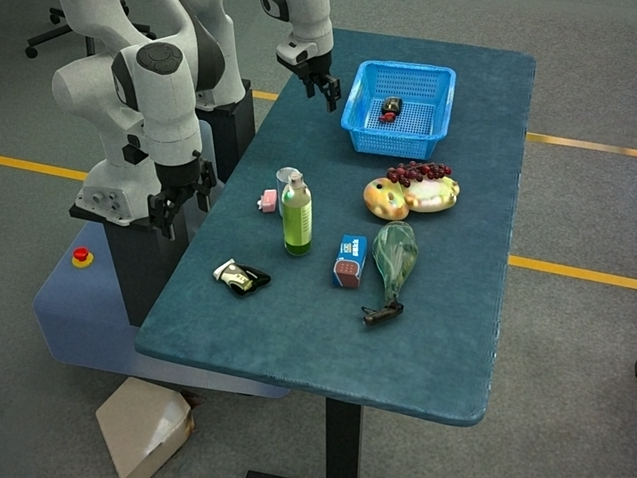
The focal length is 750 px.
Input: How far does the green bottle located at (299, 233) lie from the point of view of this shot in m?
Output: It's roughly 1.62 meters from the lens.
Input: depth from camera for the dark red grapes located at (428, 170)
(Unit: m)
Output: Estimated at 1.73 meters.
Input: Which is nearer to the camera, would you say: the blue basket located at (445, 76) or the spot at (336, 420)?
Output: The spot at (336, 420), it seems.
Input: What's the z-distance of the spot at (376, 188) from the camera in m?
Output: Maybe 1.73 meters.
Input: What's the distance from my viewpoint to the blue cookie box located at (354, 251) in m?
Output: Depth: 1.63 meters.
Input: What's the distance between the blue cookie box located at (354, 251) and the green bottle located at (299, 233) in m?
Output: approx 0.12 meters
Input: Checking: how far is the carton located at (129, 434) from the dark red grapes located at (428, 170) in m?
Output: Just about 1.09 meters.
